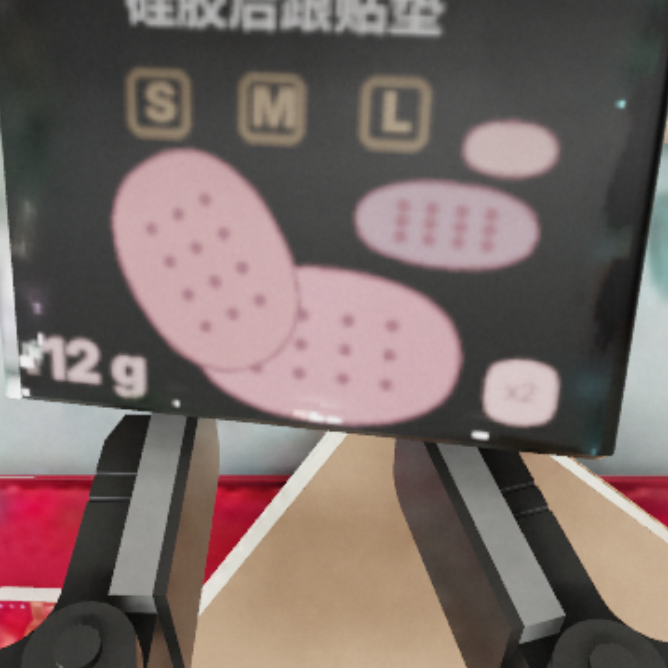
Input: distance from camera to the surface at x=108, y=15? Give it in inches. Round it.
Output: approximately 3 inches
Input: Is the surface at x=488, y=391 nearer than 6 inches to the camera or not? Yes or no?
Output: yes
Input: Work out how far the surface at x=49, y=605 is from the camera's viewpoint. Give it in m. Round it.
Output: approximately 0.21 metres
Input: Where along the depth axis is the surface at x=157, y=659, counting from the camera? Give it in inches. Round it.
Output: approximately 4 inches
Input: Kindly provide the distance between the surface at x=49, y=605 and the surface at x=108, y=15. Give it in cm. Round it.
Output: approximately 16 centimetres
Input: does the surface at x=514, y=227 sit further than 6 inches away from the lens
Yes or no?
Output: no
